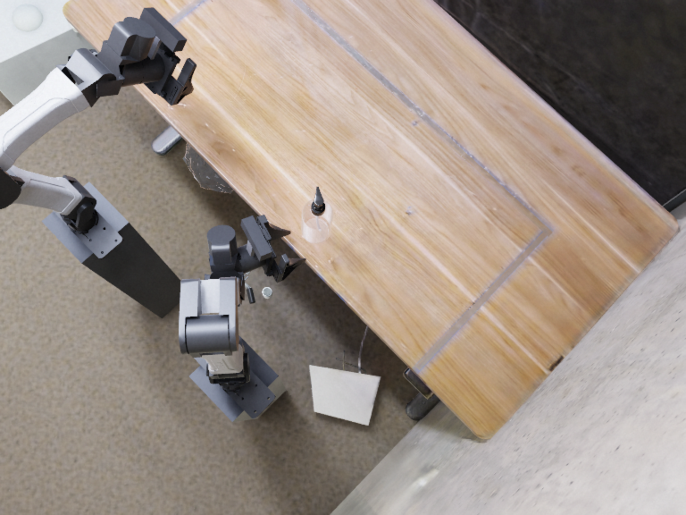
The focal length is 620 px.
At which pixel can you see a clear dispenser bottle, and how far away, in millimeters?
(317, 226), 1342 millimeters

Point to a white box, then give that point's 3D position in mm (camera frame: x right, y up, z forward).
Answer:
(352, 401), at (32, -498, 2155)

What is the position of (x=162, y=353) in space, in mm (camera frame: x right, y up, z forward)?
(-648, -344, 2238)

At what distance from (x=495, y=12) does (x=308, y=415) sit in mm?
1439

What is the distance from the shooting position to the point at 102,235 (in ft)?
4.680

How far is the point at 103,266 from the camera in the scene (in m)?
1.532

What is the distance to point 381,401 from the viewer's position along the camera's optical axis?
7.381 feet

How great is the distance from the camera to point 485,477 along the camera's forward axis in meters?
1.215

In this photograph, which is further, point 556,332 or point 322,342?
point 322,342

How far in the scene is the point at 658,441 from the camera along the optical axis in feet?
2.660

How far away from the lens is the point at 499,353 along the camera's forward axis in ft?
4.722

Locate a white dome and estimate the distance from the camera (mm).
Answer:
(29, 13), 2131 mm

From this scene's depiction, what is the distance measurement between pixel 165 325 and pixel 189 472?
20.50 inches

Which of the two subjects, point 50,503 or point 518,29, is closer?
point 518,29

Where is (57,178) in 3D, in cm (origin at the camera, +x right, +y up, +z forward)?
(-58.0, 16.1, 127.0)

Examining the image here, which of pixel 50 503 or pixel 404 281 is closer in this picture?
pixel 404 281

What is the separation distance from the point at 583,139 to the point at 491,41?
34.7cm

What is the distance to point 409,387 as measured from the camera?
2.269m

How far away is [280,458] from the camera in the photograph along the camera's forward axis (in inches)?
85.82

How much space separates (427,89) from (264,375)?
0.816 meters
